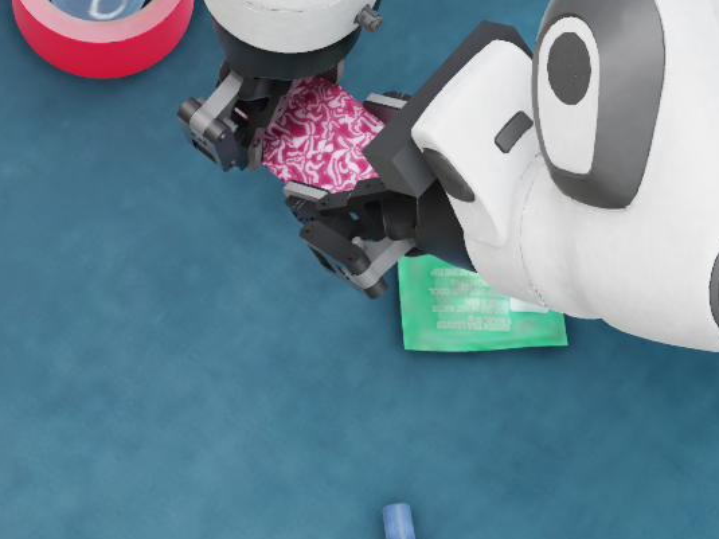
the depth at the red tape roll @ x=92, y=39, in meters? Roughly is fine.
2.0 m

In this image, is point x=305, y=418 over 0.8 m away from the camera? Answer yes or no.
yes

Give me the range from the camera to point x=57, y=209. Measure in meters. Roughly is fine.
2.0 m

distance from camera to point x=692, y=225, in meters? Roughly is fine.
1.6 m

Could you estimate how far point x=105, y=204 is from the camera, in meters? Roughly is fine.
2.0 m

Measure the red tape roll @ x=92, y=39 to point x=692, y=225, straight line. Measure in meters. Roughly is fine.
0.5 m

